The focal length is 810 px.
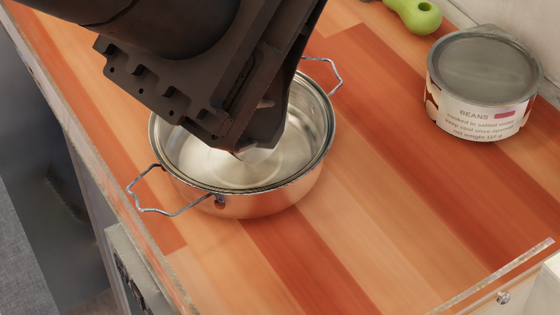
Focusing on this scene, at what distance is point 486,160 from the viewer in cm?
44.7

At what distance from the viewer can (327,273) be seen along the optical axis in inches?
15.79

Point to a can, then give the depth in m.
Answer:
[437, 100], 0.452 m

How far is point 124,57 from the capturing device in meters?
0.360

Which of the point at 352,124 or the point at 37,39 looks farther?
the point at 37,39

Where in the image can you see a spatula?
[418,15]

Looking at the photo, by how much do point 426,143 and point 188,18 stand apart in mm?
195

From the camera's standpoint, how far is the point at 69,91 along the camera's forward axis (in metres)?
0.487

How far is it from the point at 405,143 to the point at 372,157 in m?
0.022

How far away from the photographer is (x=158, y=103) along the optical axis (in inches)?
13.69

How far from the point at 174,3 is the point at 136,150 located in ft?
0.568

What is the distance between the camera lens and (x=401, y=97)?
0.480 m

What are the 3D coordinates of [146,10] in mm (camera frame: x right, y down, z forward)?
(-48, -53, 289)

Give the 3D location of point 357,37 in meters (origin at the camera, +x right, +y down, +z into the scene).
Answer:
(0.050, -0.077, 0.516)

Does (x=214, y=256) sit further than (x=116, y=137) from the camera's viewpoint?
No

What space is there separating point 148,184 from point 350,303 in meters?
0.128

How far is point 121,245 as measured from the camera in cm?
55.3

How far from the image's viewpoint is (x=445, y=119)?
454 millimetres

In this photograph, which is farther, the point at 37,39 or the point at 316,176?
the point at 37,39
